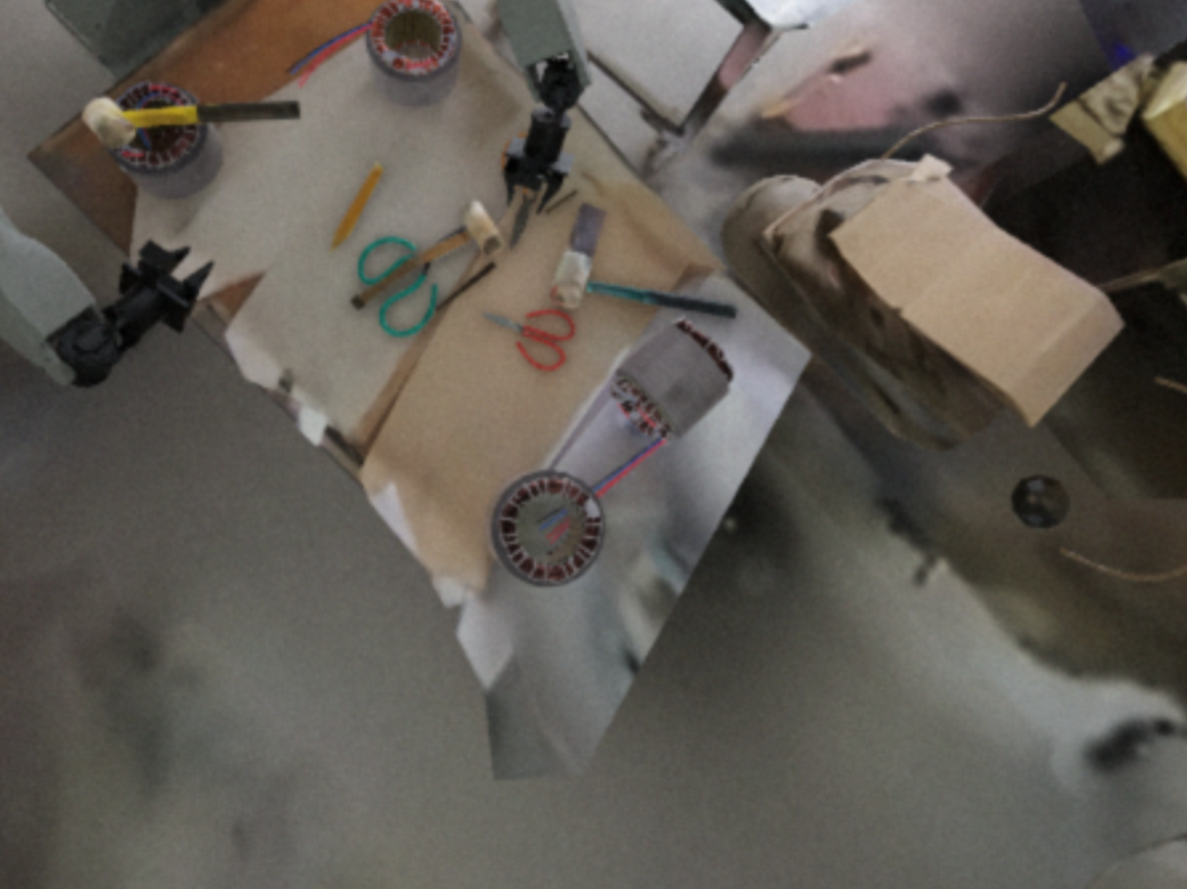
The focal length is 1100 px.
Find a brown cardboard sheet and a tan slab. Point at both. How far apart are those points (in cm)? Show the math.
Brown cardboard sheet: at (463, 412), depth ≈ 171.3 cm
Tan slab: at (957, 295), depth ≈ 199.4 cm
Offset across the image ≈ 88.3 cm
Depth offset = 199.4 - 171.3 = 28.1 cm
Total distance = √(offset across the image² + depth offset²) = √(88.3² + 28.1²) = 92.7 cm
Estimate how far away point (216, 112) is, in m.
1.564
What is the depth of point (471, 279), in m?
1.748
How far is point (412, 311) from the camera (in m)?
1.732
